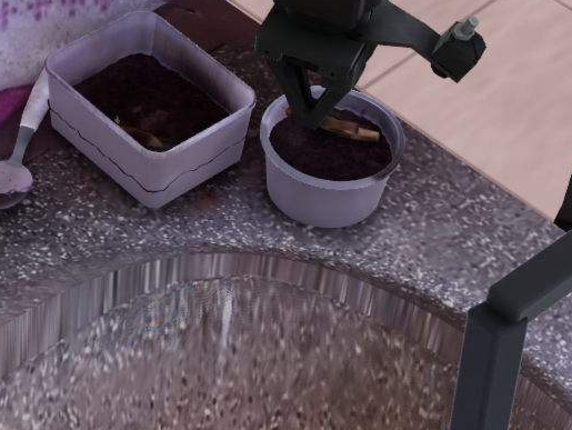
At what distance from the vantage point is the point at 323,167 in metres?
1.30

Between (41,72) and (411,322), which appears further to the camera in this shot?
(41,72)

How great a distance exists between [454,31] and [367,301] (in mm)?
208

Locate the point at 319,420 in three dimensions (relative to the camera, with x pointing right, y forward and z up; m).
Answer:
(0.024, 1.334, -0.146)

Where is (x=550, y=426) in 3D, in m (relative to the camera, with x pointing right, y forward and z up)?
(0.175, 1.242, -0.140)

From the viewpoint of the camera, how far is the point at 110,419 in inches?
51.71

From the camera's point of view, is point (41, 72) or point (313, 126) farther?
point (41, 72)

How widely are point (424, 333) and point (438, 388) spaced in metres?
0.04

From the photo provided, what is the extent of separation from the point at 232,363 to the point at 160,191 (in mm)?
135

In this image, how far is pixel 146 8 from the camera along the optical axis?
148.3cm

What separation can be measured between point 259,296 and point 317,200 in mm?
79

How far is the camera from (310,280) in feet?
4.27

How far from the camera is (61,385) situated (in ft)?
4.23

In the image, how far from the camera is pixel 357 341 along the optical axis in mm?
1311

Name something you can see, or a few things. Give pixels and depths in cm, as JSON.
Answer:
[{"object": "rectangular plastic container", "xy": [144, 91], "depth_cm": 135.6}, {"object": "brownish stalk", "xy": [331, 126], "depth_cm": 129.1}]

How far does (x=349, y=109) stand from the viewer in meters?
1.35

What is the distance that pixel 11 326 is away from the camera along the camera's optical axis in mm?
1233
